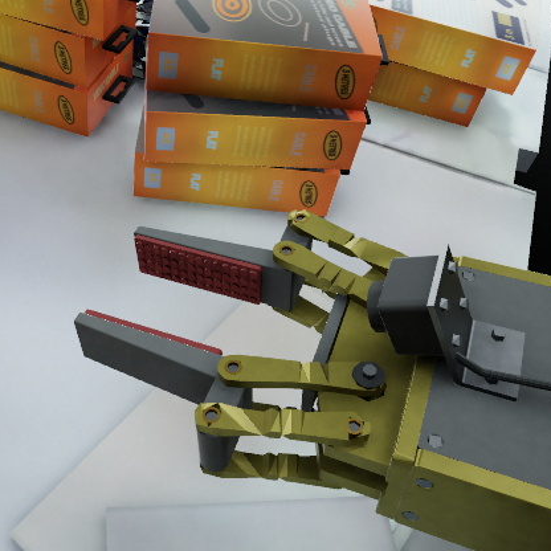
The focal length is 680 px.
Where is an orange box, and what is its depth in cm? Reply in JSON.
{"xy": [209, 119], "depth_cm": 47.8}
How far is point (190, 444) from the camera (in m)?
0.408
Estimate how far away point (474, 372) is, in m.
0.210
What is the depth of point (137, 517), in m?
0.371
